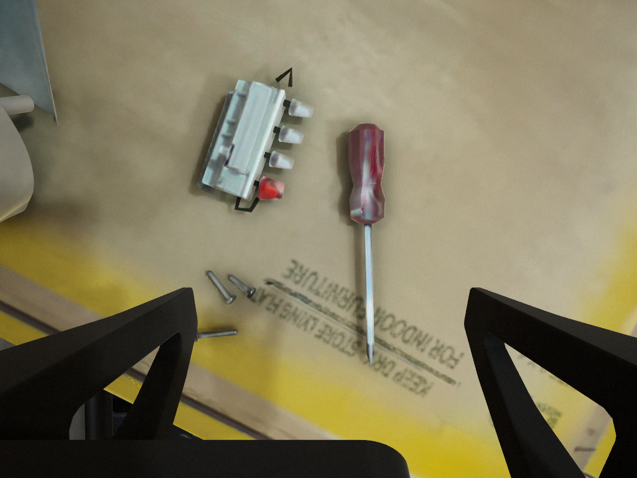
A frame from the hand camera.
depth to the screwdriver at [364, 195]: 23.2 cm
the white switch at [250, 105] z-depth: 21.9 cm
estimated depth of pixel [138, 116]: 24.5 cm
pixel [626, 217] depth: 25.9 cm
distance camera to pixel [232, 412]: 25.3 cm
